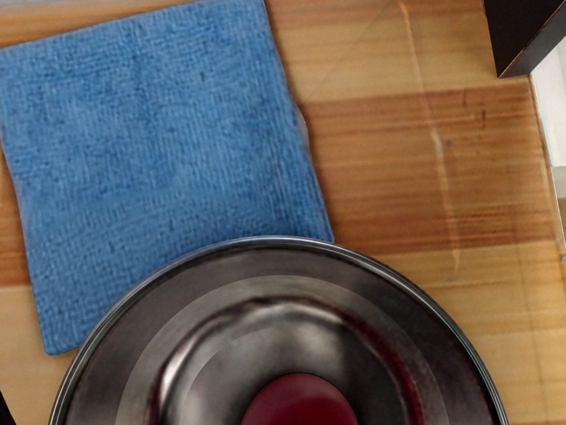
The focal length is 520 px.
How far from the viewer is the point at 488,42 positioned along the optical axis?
0.200m

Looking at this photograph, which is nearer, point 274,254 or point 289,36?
point 274,254

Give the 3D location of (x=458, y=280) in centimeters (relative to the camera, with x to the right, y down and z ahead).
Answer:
(6.1, 2.4, 18.1)

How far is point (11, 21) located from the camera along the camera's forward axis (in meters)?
0.205

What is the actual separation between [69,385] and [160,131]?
0.294 ft

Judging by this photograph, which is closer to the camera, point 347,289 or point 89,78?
point 347,289

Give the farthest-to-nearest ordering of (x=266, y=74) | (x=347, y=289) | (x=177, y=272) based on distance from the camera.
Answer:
(x=266, y=74)
(x=347, y=289)
(x=177, y=272)

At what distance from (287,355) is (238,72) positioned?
0.329 ft

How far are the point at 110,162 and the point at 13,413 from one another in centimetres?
9.0

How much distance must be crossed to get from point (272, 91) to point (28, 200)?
93 mm

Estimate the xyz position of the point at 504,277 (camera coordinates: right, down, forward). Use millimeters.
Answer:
(77, 22, 181)

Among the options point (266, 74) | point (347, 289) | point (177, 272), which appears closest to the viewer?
point (177, 272)

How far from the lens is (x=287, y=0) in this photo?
0.671 ft

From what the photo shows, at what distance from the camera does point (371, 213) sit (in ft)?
0.613

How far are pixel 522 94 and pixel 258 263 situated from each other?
0.120 m

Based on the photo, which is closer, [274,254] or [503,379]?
[274,254]

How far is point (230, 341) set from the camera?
0.580 ft

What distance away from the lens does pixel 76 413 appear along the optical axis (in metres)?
0.137

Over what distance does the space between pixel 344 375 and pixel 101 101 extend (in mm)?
127

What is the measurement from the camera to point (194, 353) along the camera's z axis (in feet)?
0.577

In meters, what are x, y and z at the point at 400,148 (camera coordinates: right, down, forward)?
(0.043, -0.023, 0.192)

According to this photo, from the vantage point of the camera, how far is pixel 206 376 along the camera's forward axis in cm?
17.4

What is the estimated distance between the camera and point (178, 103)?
18.7cm
